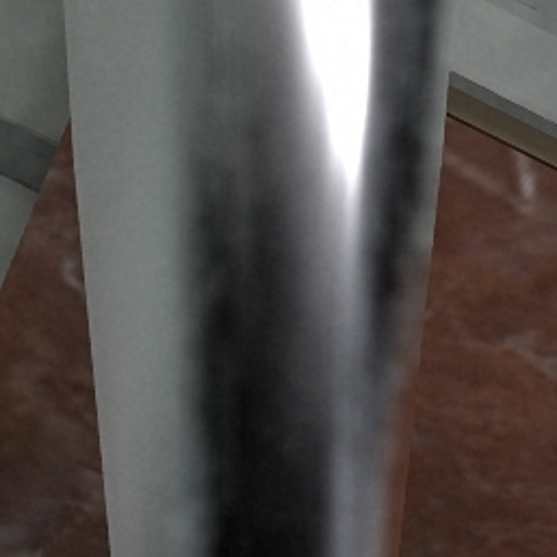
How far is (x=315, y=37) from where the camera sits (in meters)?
0.087

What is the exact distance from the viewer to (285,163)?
0.090m

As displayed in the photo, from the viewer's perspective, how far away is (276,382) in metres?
0.095

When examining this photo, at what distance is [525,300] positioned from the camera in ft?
0.611

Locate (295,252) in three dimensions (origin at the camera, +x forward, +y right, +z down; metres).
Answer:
(0.092, 0.001, -0.002)

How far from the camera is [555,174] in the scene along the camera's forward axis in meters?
0.178

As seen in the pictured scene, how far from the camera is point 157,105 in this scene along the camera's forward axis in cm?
9.0

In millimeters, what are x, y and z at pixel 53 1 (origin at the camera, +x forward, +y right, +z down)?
(191, -30, -36)

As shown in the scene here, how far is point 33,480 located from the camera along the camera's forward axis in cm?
21.4

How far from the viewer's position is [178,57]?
88 millimetres

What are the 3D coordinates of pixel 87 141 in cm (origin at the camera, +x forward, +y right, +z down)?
(9.4, -1.2, -0.9)

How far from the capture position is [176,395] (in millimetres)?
96
